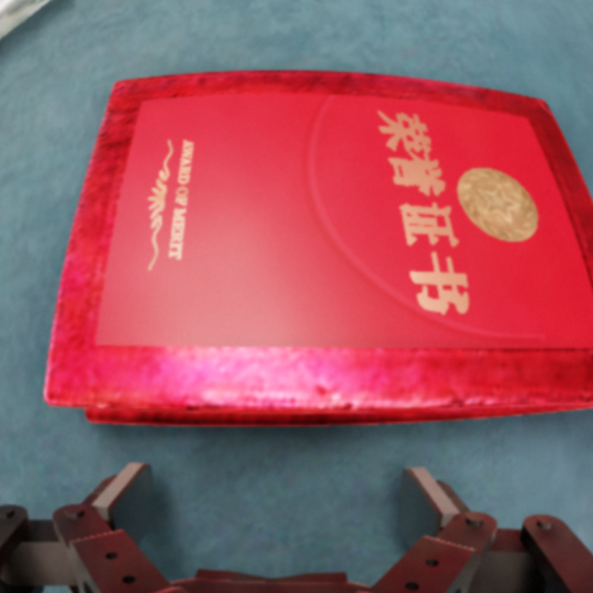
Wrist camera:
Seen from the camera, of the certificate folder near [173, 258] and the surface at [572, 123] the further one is the surface at [572, 123].
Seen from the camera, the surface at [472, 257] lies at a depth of 14.7 cm.
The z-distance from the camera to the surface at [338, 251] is 14.5 cm.
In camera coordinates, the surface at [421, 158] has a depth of 16.5 cm.
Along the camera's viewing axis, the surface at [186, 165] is 15.9 cm out.
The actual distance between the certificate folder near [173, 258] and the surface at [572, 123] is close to 22.3 cm.
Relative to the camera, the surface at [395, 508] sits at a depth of 15.0 cm.
